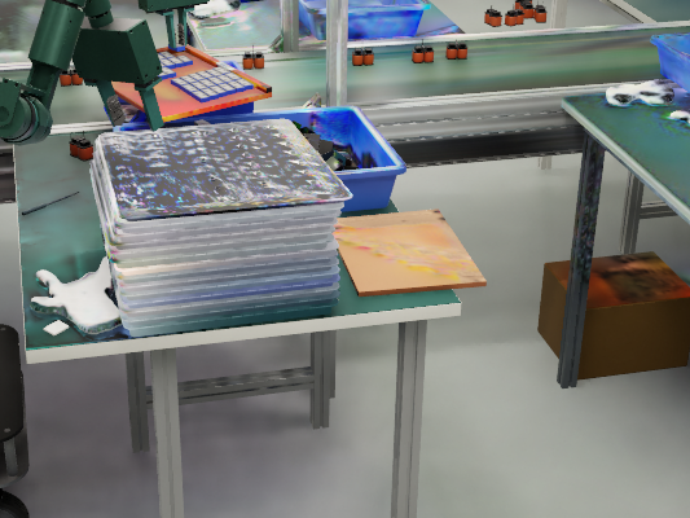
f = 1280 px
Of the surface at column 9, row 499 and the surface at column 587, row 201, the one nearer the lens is the surface at column 9, row 499.
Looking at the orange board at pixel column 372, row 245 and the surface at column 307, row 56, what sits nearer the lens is the orange board at pixel column 372, row 245.
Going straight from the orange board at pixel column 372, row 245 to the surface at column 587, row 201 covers 3.1 ft.
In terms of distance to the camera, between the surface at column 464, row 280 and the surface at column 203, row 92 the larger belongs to the surface at column 203, row 92.
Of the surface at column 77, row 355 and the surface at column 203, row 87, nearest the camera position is the surface at column 77, row 355.
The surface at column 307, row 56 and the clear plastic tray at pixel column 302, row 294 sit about 4.4 ft from each other.
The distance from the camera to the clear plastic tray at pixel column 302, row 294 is 6.8 ft.
